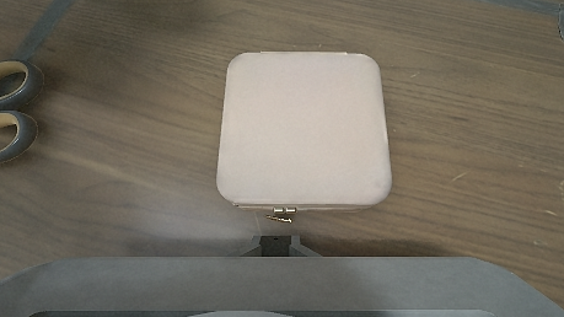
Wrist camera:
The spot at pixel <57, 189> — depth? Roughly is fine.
Roughly 20 cm.
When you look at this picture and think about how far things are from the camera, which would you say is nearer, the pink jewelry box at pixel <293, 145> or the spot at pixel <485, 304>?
the spot at pixel <485, 304>
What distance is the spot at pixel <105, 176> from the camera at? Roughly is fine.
It's roughly 20 cm from the lens.
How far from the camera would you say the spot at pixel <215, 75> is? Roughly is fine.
22 cm, roughly.
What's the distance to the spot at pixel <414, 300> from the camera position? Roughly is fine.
It's roughly 9 cm from the lens.
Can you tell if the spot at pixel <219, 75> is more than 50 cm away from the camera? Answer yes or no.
No
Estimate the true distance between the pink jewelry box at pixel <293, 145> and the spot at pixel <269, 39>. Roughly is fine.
Roughly 13 cm in a straight line.
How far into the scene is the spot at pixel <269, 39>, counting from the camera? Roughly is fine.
About 23 cm from the camera.
